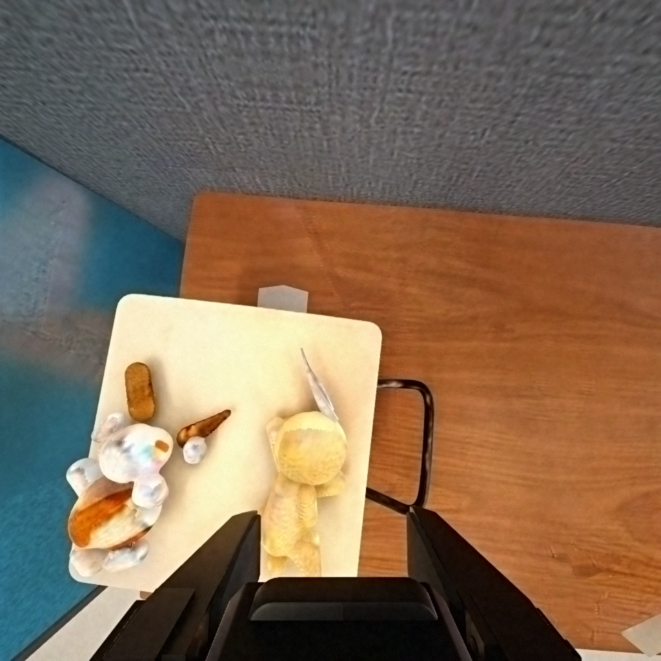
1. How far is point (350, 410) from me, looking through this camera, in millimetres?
About 131 mm
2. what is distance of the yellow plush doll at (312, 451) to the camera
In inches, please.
About 3.9 in
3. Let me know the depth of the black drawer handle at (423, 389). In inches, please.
About 7.4 in
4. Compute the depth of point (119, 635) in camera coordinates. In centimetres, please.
About 4.6 cm
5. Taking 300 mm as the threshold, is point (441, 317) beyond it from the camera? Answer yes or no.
No
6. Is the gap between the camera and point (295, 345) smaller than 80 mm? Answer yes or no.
No
